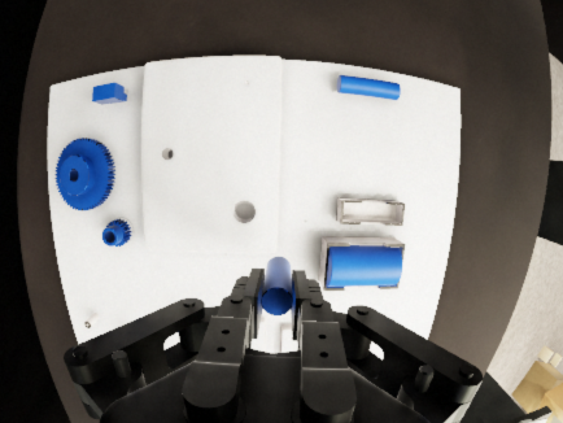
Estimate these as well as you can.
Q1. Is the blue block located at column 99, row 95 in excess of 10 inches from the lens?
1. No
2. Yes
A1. 1. No

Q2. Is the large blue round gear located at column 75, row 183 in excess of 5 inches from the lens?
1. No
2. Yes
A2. 2. Yes

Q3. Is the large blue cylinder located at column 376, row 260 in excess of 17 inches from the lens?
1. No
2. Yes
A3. 1. No

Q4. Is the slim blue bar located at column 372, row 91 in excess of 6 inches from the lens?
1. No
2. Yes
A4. 2. Yes

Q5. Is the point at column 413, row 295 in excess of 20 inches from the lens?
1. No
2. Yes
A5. 1. No

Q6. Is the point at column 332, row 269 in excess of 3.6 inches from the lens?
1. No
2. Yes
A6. 2. Yes

